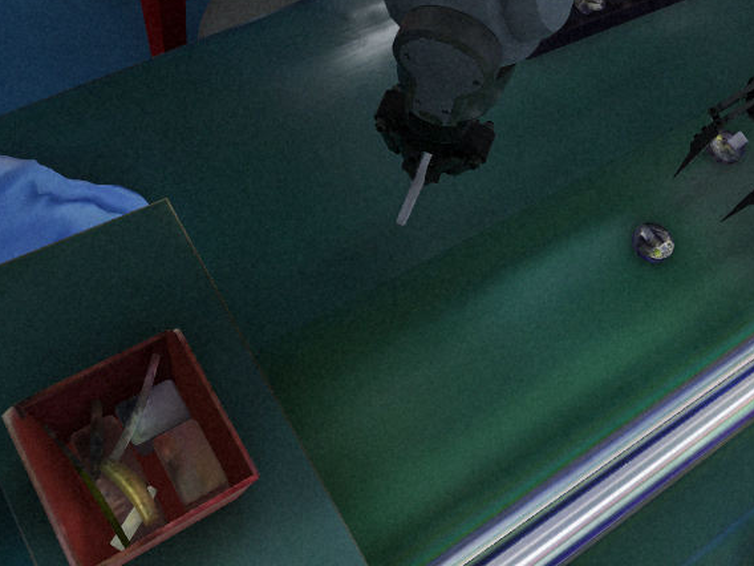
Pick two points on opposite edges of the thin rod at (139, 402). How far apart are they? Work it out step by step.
True size: about 7.3 cm
Endpoints: (115, 460), (160, 354)
Apparent size = sqrt((160 - 115)^2 + (460 - 354)^2) = 115 px
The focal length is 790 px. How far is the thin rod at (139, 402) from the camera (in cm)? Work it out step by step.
Depth = focal length * true size / apparent size = 790 * 7.3 / 115 = 50.1 cm
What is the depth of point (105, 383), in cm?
52.4
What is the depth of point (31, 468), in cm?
46.5
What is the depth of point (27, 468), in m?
0.464
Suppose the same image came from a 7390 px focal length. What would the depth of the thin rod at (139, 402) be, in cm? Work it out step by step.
Depth = focal length * true size / apparent size = 7390 * 7.3 / 115 = 469.1 cm
